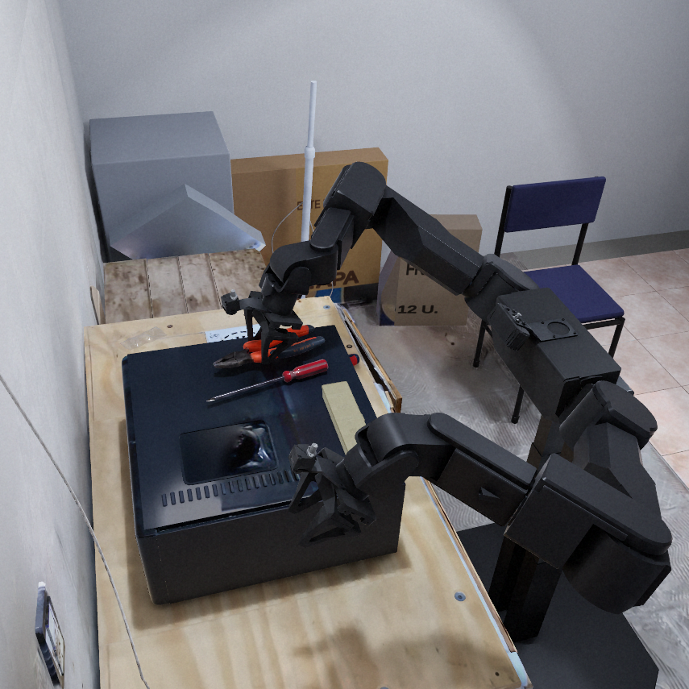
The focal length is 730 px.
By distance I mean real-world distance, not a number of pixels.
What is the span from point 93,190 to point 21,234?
1.96 meters

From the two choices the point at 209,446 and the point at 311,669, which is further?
the point at 209,446

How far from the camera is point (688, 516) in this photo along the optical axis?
2.57 meters

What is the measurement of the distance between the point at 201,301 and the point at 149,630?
1232mm

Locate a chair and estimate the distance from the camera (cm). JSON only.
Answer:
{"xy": [576, 195], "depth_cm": 271.7}

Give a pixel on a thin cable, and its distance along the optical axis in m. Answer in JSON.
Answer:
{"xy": [14, 400], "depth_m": 0.517}

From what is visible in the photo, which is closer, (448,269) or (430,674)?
(430,674)

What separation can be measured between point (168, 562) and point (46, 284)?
0.52 m

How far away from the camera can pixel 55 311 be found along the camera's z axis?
51.01 inches

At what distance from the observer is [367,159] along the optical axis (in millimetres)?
3040

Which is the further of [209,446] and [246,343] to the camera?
[246,343]

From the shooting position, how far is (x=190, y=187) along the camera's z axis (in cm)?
274.8

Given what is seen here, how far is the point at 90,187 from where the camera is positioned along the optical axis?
2787mm

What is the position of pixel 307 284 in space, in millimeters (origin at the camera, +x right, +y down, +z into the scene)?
(-63, -102, 1253)

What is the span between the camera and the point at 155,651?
3.575ft

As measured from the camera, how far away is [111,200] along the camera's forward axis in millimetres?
2697

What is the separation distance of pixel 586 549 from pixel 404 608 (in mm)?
395

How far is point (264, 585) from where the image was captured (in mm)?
1184

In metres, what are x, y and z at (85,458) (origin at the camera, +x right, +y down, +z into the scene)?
(-0.489, 0.216, 1.379)
